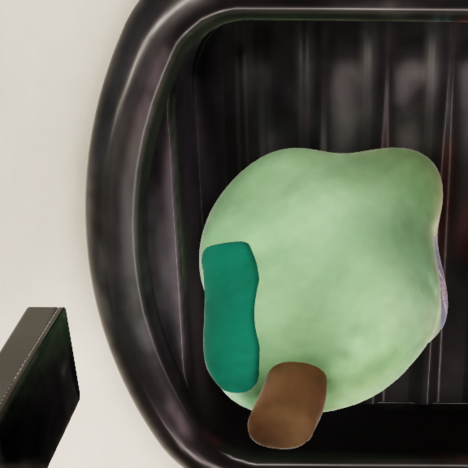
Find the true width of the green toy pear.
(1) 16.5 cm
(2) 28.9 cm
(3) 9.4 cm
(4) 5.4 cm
(4) 5.4 cm
